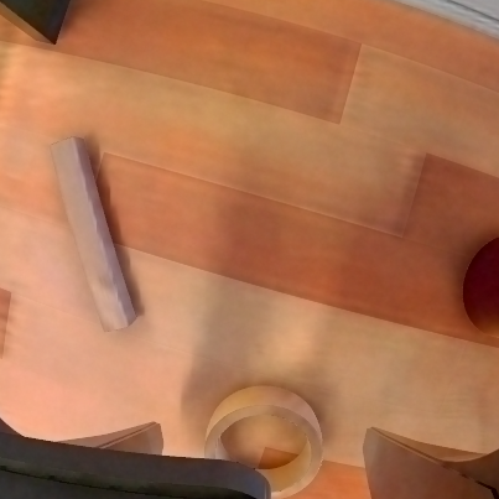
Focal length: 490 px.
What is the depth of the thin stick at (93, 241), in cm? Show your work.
Physical size ~ 6.6 cm
Endpoints: (64, 140), (119, 329)
Size in pixels = sqrt((119 - 64)**2 + (329 - 140)**2) = 197 px
Depth = focal length * physical size / size in pixels = 490 * 6.6 / 197 = 16.4 cm
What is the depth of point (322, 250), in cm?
16.3
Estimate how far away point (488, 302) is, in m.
0.148
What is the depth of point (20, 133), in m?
0.162
